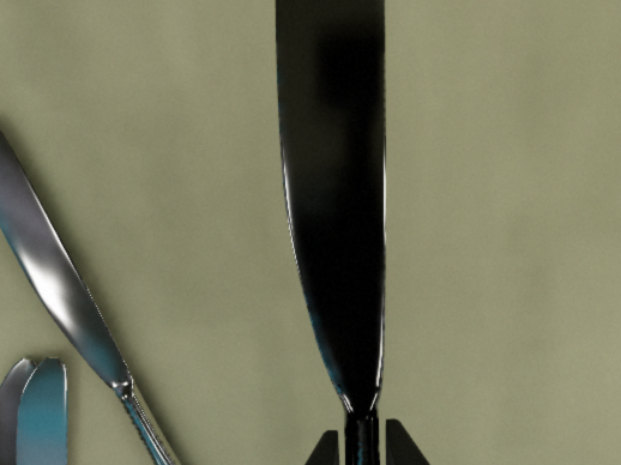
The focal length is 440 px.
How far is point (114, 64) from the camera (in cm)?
13.8
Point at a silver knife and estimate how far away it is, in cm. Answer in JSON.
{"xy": [330, 254], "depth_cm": 8.7}
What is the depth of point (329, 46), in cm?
7.4
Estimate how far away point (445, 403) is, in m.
0.183
